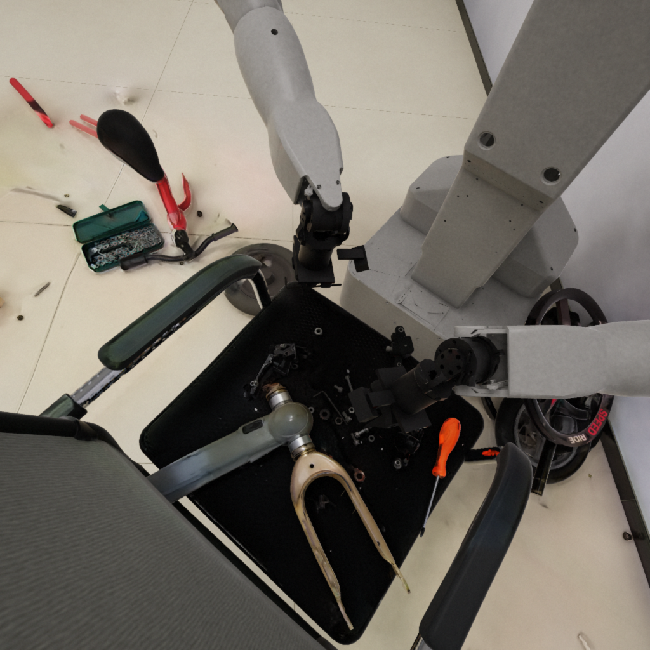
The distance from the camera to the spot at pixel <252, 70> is 590 mm.
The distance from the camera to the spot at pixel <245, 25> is 589 mm.
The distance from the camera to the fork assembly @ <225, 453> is 631 mm.
